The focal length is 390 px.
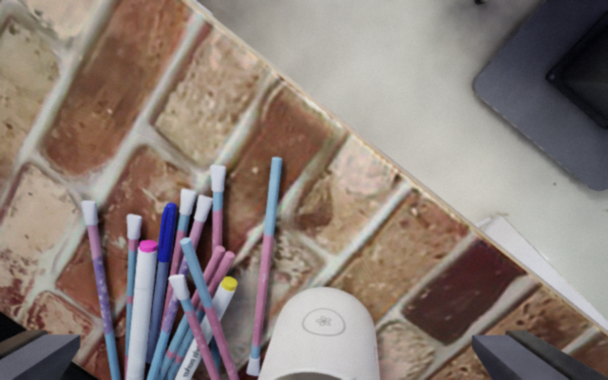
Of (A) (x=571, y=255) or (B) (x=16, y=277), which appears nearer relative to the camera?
(B) (x=16, y=277)

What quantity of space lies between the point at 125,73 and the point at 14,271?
200 mm

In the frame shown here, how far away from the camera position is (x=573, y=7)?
2.760 ft

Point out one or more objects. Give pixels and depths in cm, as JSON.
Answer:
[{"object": "slim writing utensil", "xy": [176, 265], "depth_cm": 29.7}, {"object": "pen", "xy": [164, 240], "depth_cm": 28.9}, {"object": "white marker", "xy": [137, 370], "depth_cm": 32.2}]

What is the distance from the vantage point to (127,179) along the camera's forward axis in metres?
0.29

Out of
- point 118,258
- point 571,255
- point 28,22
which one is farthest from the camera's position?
point 571,255

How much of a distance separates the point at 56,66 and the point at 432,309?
0.32 meters

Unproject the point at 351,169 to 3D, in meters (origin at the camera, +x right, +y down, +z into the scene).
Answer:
(0.032, -0.014, 0.266)

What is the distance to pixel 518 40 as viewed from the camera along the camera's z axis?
873mm

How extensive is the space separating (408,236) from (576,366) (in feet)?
0.69

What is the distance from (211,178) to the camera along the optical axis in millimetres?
273

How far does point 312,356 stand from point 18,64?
0.28 metres

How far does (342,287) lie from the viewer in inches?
11.55

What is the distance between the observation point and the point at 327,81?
992mm

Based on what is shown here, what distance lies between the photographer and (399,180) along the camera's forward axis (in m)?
0.26

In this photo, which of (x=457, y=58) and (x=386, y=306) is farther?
(x=457, y=58)

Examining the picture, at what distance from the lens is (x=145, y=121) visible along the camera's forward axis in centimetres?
27.4

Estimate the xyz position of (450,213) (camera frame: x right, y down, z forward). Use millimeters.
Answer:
(100, 16, 266)
